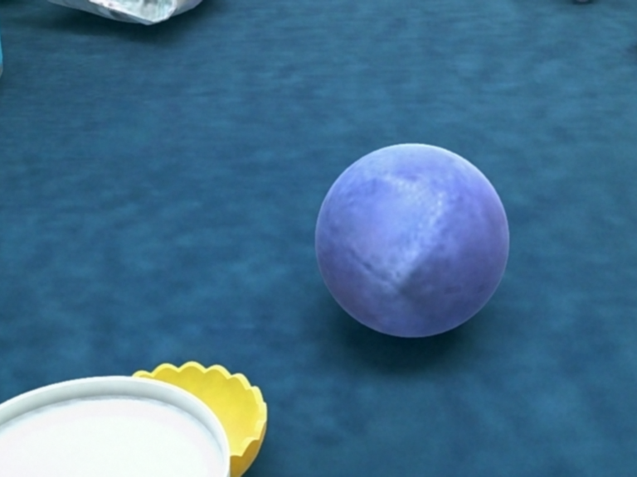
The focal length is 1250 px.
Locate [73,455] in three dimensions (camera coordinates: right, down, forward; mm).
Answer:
(-47, 42, 241)

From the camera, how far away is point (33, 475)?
9.27 inches

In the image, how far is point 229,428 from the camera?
14.20 inches

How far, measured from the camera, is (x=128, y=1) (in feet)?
2.08

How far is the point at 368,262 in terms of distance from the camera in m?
0.38

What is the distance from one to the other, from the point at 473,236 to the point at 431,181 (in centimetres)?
2.1

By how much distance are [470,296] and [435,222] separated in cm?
2.7

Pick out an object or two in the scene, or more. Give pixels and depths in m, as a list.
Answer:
- purple ball (383, 257): 0.373 m

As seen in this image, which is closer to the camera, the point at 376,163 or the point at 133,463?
the point at 133,463

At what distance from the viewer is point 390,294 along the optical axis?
0.38 m

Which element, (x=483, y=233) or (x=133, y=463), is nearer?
(x=133, y=463)

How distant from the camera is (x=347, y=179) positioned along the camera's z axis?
39.1cm

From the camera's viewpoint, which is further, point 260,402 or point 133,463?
point 260,402

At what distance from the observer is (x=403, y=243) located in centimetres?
37.2

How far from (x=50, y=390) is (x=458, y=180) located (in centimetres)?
16.9

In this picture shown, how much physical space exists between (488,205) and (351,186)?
4.3 cm

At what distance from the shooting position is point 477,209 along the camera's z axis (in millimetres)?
380

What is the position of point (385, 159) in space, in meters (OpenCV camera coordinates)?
(0.021, -0.025, 0.388)
